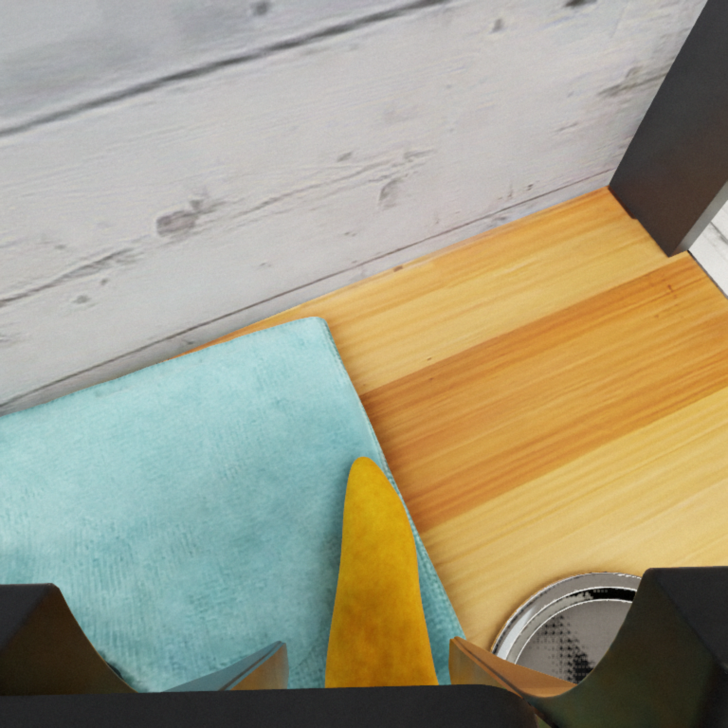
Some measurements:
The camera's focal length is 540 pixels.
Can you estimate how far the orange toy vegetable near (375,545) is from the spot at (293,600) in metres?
About 0.041 metres, straight-line.
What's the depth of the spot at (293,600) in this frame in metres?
The spot at (293,600) sits about 0.186 metres away.
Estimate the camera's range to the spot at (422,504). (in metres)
I'd say 0.207 metres.
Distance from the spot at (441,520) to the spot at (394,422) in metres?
About 0.042 metres.
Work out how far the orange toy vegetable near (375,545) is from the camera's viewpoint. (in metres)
It's roughly 0.169 metres from the lens.
